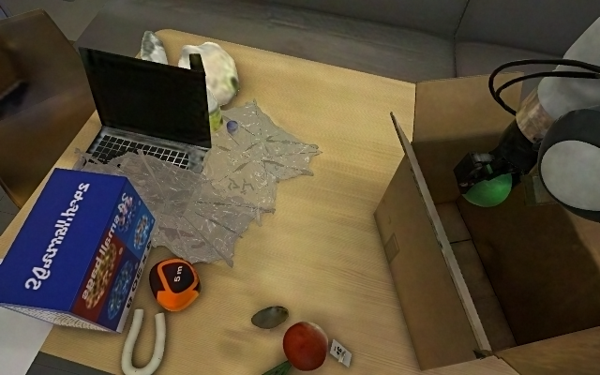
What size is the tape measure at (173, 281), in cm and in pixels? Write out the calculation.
Real size ≈ 10.1 cm
Endpoints: (163, 260), (186, 306)
Size in the image = sqrt((186 - 163)^2 + (306 - 260)^2) = 51 px
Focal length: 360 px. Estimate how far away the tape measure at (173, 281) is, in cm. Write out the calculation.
Depth = focal length * real size / size in the image = 360 * 10.1 / 51 = 71.3 cm
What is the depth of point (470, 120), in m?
0.624
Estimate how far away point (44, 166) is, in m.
1.165
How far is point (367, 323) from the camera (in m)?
0.716
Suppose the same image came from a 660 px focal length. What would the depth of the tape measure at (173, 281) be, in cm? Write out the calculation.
Depth = focal length * real size / size in the image = 660 * 10.1 / 51 = 130.7 cm
